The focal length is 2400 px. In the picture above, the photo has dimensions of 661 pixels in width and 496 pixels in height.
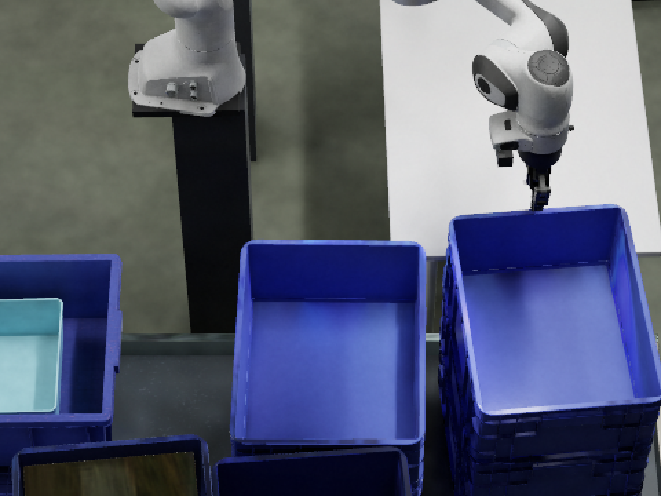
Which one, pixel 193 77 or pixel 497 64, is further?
pixel 193 77

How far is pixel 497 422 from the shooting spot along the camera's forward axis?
3.969 m

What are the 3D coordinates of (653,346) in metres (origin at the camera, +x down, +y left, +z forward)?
(0.165, -0.543, 4.025)

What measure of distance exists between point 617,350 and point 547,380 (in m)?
0.142

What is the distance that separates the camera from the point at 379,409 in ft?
13.624

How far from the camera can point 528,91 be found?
12.725 feet

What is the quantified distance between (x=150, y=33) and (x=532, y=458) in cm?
201.7

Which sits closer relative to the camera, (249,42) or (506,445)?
(506,445)

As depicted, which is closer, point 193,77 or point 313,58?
point 193,77

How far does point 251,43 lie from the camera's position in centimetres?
516.9

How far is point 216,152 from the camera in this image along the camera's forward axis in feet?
15.296

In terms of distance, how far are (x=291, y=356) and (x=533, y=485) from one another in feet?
1.576

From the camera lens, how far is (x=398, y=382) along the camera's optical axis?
13.732ft

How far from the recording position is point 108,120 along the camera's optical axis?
18.293 feet

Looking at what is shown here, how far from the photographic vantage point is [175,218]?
5406 millimetres

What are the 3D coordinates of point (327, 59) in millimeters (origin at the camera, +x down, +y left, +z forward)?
(-446, 8, 5684)

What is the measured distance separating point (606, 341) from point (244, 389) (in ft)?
2.122
